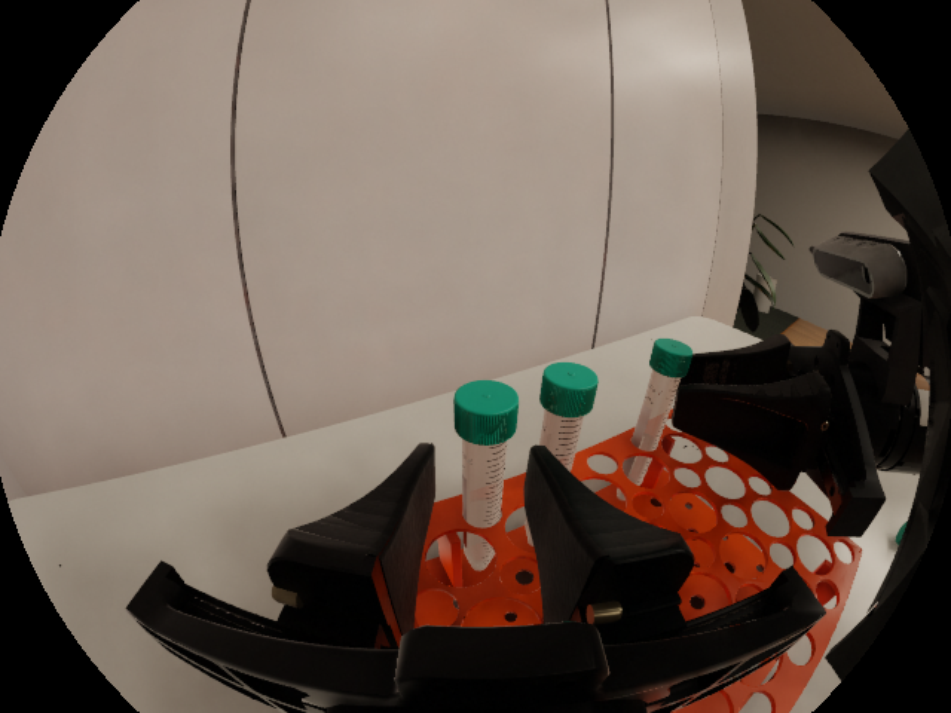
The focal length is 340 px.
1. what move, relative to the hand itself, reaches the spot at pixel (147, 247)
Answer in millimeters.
264 mm to the left, 107 mm up and 84 mm forward in the gripper frame.
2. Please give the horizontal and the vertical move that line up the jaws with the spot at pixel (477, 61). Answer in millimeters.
Slide 0 mm to the left and 272 mm up.
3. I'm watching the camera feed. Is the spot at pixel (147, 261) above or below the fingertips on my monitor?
In the picture, the spot at pixel (147, 261) is above the fingertips.
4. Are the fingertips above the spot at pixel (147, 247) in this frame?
No.
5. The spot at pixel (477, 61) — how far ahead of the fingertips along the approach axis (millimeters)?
Roughly 206 mm.
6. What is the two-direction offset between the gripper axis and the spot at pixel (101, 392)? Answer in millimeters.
In the gripper's own frame, pointing the fingers straight at the spot at pixel (101, 392) calls for a shift of 352 mm to the left and 11 mm down.
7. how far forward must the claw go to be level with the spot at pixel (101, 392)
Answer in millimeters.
Roughly 53 mm.
